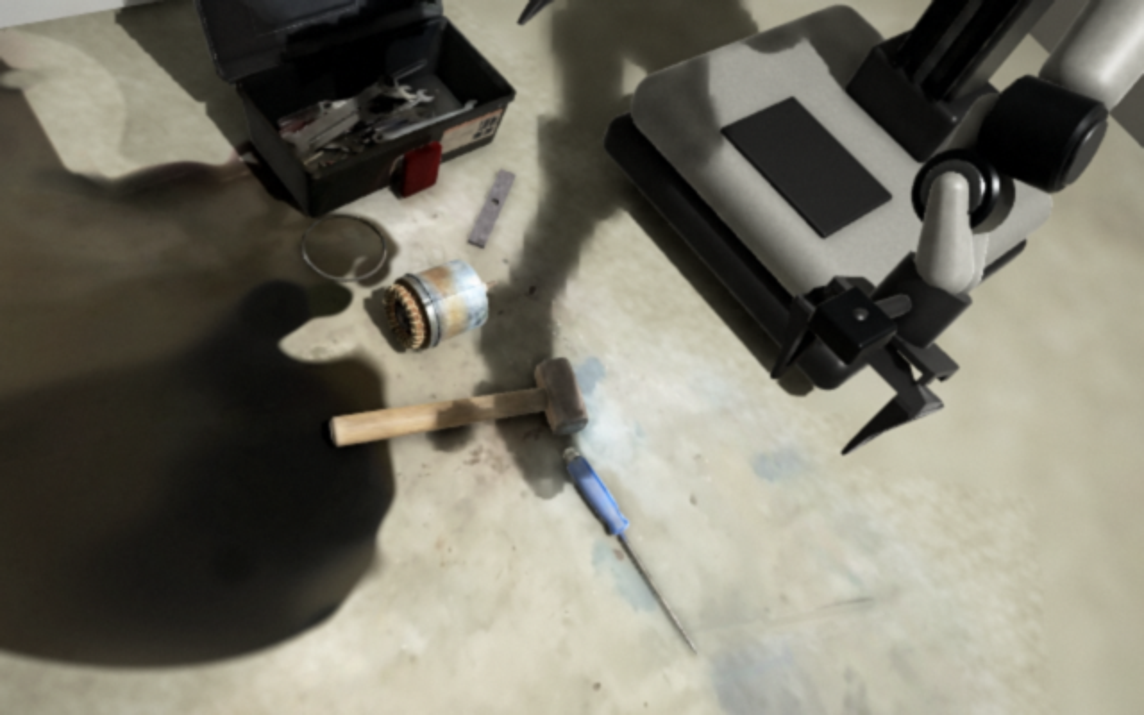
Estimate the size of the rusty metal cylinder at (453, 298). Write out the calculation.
Physical size ≈ 14.3 cm
Edges: (388, 321), (496, 284)
Size in pixels = √((496 − 388)² + (321 − 284)²) = 114 px
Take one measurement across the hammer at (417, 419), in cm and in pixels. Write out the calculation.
Physical size ≈ 29.5 cm
Edges: (330, 434), (580, 393)
Size in pixels = √((580 − 330)² + (434 − 393)²) = 253 px
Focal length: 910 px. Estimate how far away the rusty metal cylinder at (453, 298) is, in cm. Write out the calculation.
Distance = focal length × physical size ÷ size in pixels = 910 × 14.3 ÷ 114 = 114.1 cm
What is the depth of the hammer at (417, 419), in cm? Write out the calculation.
Distance = focal length × physical size ÷ size in pixels = 910 × 29.5 ÷ 253 = 106.1 cm
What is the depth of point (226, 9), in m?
1.159
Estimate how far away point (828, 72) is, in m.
1.308
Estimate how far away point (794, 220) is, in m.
1.134
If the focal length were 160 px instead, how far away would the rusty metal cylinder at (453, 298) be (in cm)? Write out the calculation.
Distance = focal length × physical size ÷ size in pixels = 160 × 14.3 ÷ 114 = 20.1 cm
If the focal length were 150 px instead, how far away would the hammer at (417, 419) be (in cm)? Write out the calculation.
Distance = focal length × physical size ÷ size in pixels = 150 × 29.5 ÷ 253 = 17.5 cm
